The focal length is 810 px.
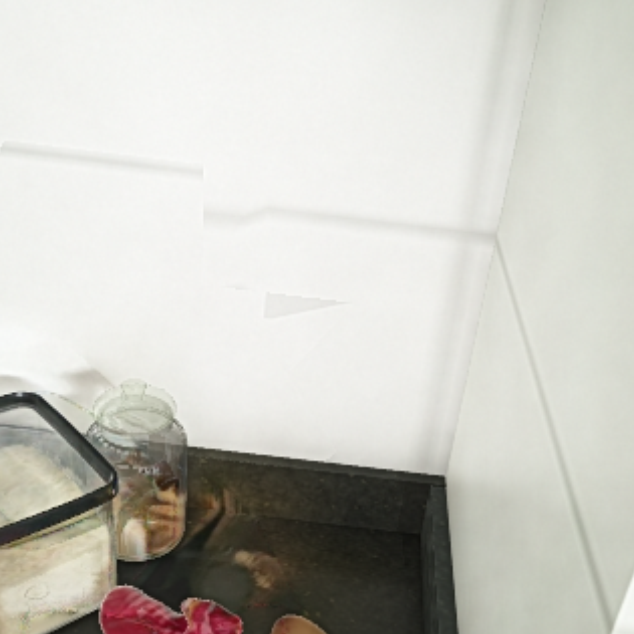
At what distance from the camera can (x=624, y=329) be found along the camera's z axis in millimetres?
425

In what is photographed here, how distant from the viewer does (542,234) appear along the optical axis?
2.124 feet

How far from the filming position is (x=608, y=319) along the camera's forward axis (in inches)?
17.87

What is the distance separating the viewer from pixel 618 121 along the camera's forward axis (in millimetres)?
485

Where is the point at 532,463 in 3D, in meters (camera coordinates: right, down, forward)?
(0.158, 0.108, 0.583)

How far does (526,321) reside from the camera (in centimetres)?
66.5

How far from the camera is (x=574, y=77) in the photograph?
0.61 m

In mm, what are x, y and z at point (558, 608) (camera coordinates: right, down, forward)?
(145, 176, 474)

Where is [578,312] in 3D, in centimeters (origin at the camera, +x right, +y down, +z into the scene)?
(16.8, -0.2, 51.6)

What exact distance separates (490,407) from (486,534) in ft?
0.41

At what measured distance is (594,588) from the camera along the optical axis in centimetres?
41.7

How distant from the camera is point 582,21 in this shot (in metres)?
0.61

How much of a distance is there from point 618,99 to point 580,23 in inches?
5.94

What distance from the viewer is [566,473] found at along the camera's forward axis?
0.49 metres
